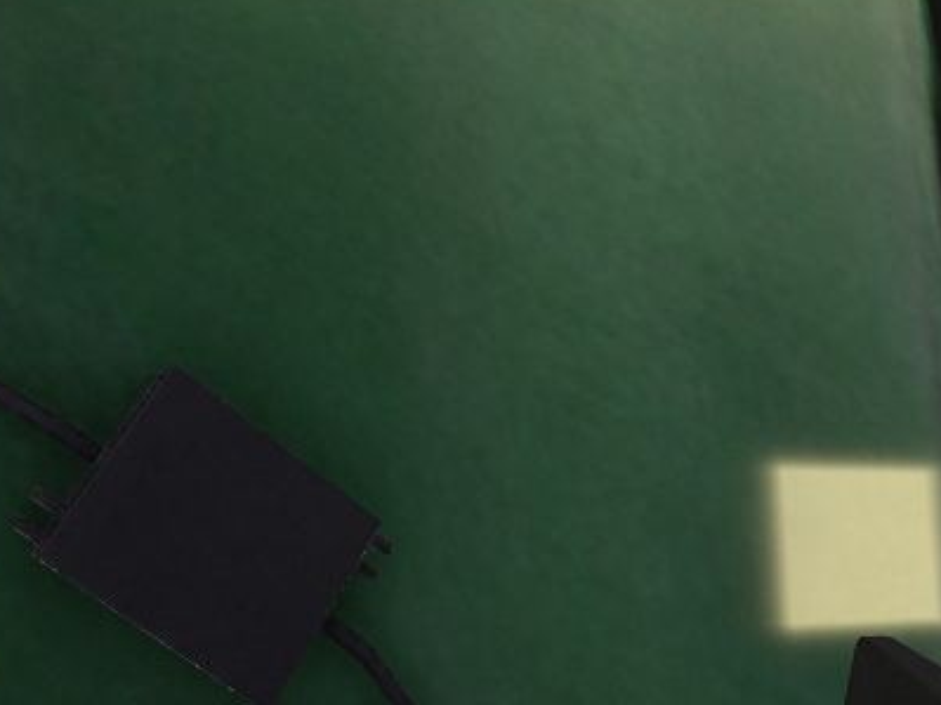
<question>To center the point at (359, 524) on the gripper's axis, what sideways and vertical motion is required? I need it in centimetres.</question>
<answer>0.9 centimetres left; 10.2 centimetres down.</answer>
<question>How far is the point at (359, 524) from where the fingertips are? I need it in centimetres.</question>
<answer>19.7 centimetres.</answer>
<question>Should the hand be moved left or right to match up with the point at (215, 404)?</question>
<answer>Left.</answer>
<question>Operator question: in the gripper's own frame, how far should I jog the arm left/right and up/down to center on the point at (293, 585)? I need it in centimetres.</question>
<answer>2.6 centimetres left; 11.0 centimetres down.</answer>
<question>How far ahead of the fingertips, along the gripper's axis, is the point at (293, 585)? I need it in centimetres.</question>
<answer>15.3 centimetres.</answer>
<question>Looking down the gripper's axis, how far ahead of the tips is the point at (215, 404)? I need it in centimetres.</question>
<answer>16.9 centimetres.</answer>
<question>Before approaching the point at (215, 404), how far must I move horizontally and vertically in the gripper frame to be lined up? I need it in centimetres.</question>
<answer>4.6 centimetres left; 6.5 centimetres down.</answer>
